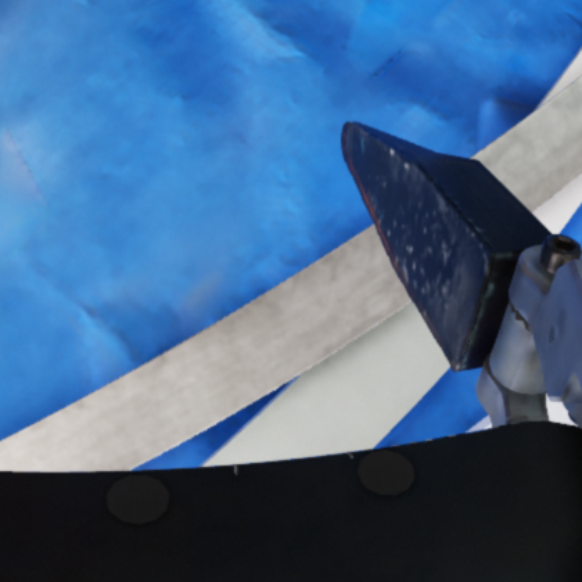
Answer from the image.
What's the distance to the long grey metal bar at (277, 322) from the camera position? Roughly is fine. Write numbers in words.
Answer: twenty-eight centimetres
Say which is nearer to the lens: the spot at pixel (518, 250) or the spot at pixel (187, 344).
Answer: the spot at pixel (518, 250)
Given the spot at pixel (284, 536) and the spot at pixel (189, 427), return the one closer to the camera.
Answer: the spot at pixel (284, 536)
Checking: how far is the spot at pixel (413, 226) from my camera right now? Roughly is fine. Write numbers in words.
Answer: eleven centimetres
Work out how far the long grey metal bar at (277, 322) is from the spot at pixel (494, 288). Roughly is fine. Write numbers in words.
Answer: twenty centimetres
What's the camera depth reading for the spot at pixel (494, 288)? Roughly is fine. Write numbers in words.
Answer: nine centimetres
What's the range from the camera to the spot at pixel (392, 196)? Roughly is fine. Write numbers in words.
Answer: eleven centimetres
